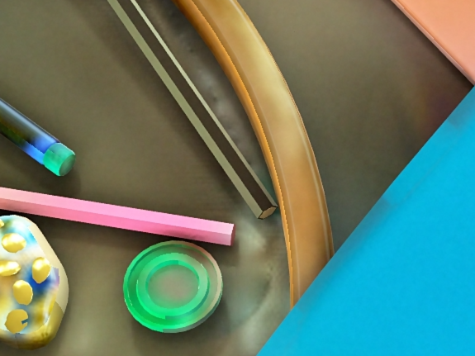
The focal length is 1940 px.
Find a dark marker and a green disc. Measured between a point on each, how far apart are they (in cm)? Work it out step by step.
Dark marker: pixel (37, 144), depth: about 62.8 cm
Green disc: pixel (183, 274), depth: about 60.6 cm
Gap across the image: about 6.4 cm
Depth gap = 62.8 - 60.6 = 2.2 cm
Total distance = sqrt(gap across the image^2 + depth gap^2) = sqrt(6.4^2 + 2.2^2) = 6.8 cm
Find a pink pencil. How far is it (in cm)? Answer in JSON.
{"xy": [92, 211], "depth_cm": 61.8}
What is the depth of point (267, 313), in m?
0.608
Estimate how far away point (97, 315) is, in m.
0.607
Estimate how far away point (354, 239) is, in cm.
58.4
